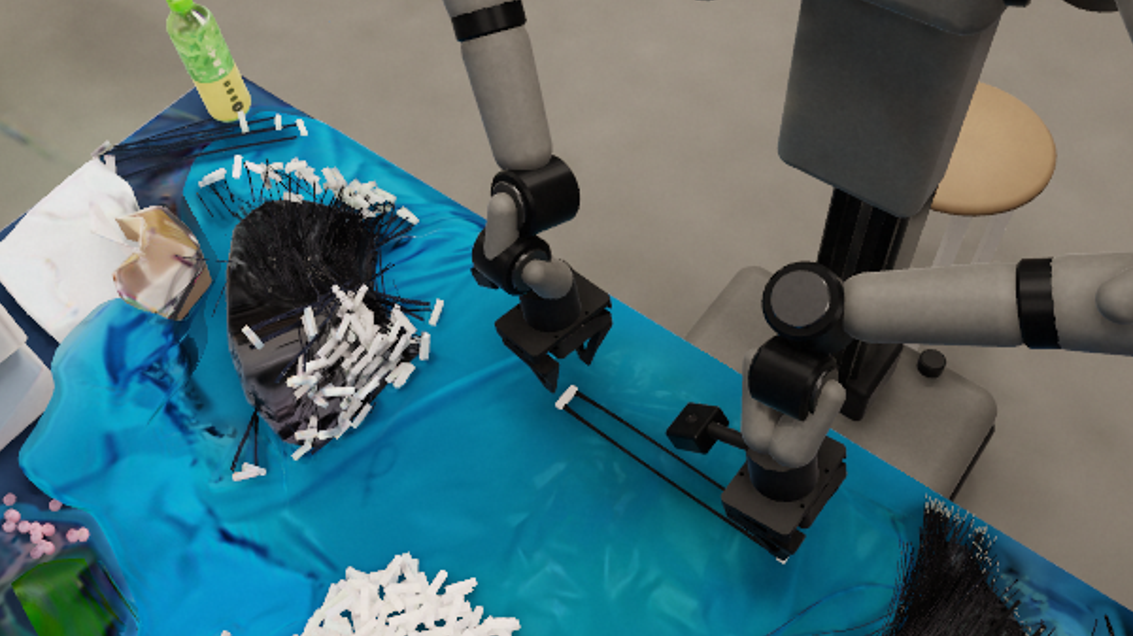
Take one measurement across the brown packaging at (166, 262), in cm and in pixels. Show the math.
Real size ≈ 10.5 cm
Opposite edges: (113, 280), (201, 251)
Apparent size = √((201 − 113)² + (280 − 251)²) = 93 px
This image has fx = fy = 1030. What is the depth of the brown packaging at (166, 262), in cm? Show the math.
Distance = focal length × real size / apparent size = 1030 × 10.5 / 93 = 116.3 cm
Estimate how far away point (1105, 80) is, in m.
2.313
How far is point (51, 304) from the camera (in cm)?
121.8
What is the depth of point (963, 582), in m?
0.927
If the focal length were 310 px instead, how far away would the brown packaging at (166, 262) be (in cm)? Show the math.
Distance = focal length × real size / apparent size = 310 × 10.5 / 93 = 35.0 cm
